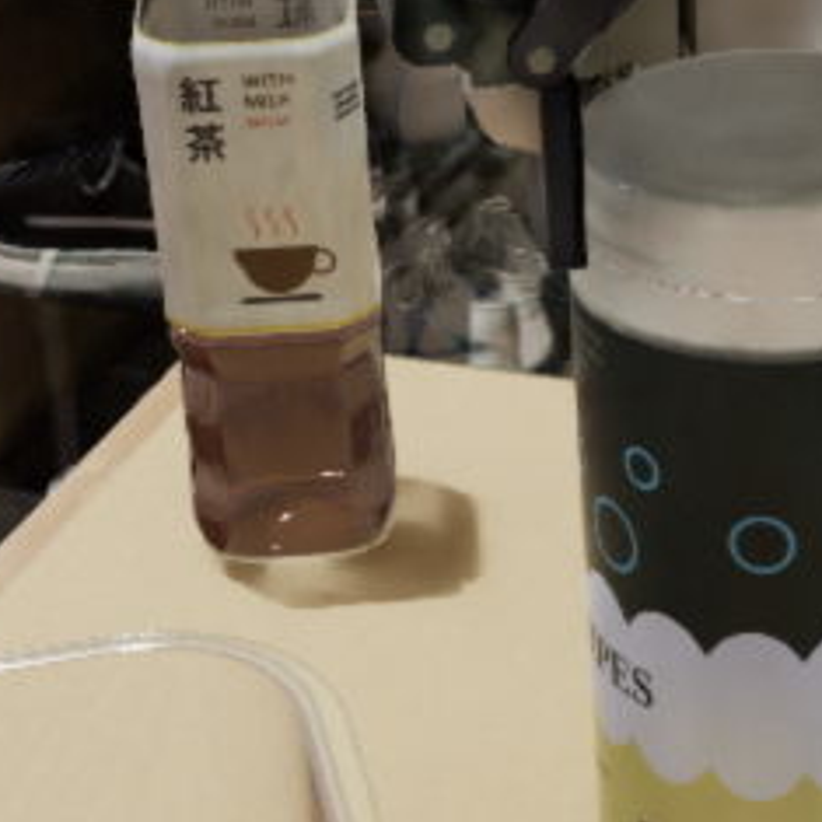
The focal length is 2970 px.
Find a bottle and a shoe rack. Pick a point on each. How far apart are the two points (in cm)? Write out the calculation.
Bottle: pixel (260, 208), depth ≈ 80.1 cm
Shoe rack: pixel (36, 463), depth ≈ 210.7 cm
Difference in the image plane ≈ 36.9 cm
Depth difference = 210.7 - 80.1 = 130.6 cm
Straight-line distance = √(difference in the image plane² + depth difference²) = √(36.9² + 130.6²) = 135.7 cm
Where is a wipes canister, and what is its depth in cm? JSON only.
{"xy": [711, 627], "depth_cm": 60.7}
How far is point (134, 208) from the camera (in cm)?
185.6
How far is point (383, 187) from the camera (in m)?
2.028
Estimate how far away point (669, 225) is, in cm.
56.6
